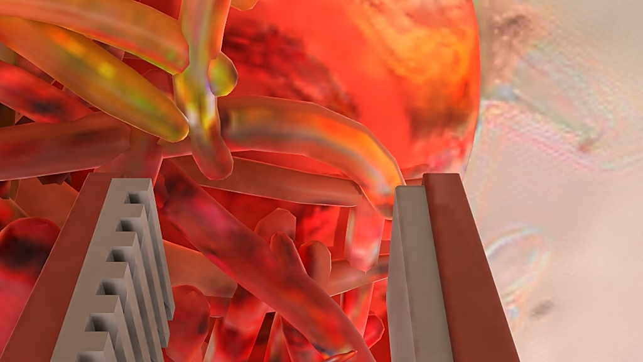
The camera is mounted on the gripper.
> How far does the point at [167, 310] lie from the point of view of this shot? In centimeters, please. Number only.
8.8
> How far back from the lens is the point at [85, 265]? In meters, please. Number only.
0.068
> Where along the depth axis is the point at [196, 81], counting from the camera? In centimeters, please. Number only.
11.2
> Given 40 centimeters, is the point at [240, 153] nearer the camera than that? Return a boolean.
true
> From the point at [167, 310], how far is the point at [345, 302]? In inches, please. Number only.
2.9
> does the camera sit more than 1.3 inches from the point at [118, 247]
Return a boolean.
true
